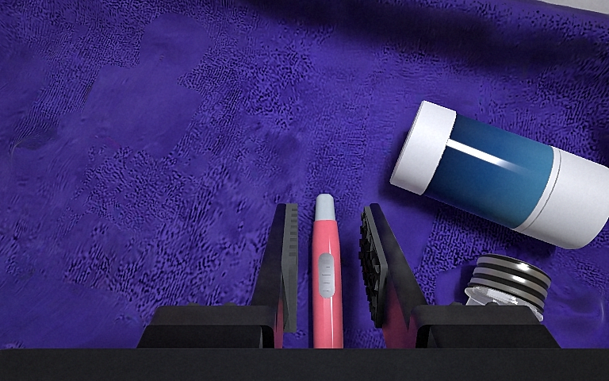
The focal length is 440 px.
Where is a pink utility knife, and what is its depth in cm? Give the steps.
Pixel: (329, 238)
Opposite edges: (311, 271), (340, 270)
Size in the image = sqrt((340 - 311)^2 + (271 - 270)^2) = 29 px
True size: about 1.2 cm
Distance from the camera = focal length * true size / size in the image = 440 * 1.2 / 29 = 18.2 cm
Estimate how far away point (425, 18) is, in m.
0.191
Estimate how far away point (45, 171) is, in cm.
20.9
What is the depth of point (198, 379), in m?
0.073
